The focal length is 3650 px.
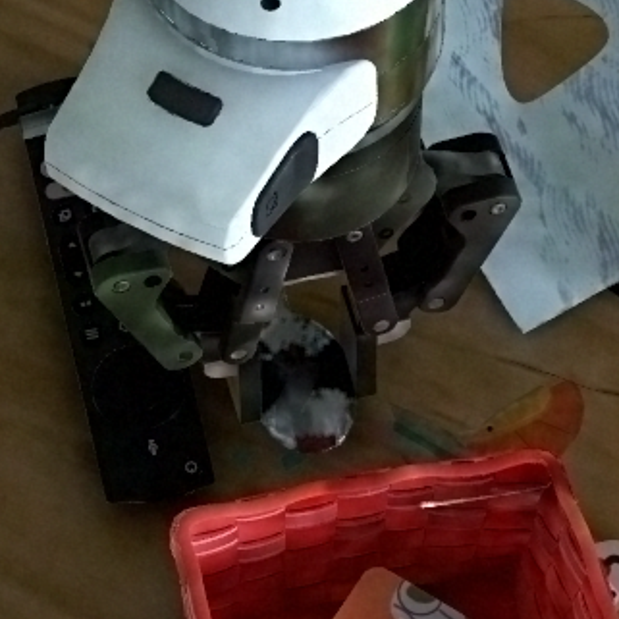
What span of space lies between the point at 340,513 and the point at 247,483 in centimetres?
7.7

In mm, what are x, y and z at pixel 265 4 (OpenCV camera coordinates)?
(-12, -82, 991)

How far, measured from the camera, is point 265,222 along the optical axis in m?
1.011

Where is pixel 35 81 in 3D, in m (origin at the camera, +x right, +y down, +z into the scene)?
(-0.095, -0.079, 1.276)

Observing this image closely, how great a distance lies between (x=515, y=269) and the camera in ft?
4.061

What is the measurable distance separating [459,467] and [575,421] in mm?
106

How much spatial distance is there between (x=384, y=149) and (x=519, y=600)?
19.9 cm

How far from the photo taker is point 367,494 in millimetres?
1134

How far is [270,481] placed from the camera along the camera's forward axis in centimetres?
121.3

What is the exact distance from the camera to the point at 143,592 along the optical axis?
1194 millimetres

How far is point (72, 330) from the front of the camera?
3.992ft

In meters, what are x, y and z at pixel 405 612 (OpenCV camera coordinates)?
(0.030, 0.096, 1.150)

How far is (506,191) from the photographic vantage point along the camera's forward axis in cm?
113.2

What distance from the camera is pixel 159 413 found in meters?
1.203

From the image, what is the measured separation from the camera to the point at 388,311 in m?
1.164
